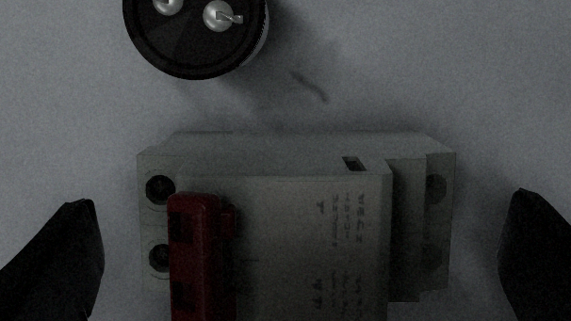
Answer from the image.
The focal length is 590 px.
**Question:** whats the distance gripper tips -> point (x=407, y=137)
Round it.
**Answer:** Around 4 cm.

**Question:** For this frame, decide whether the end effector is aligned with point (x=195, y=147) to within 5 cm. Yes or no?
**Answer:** Yes.

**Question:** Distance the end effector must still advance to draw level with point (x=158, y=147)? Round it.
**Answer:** Around 1 cm.

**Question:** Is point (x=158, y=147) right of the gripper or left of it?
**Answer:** Left.

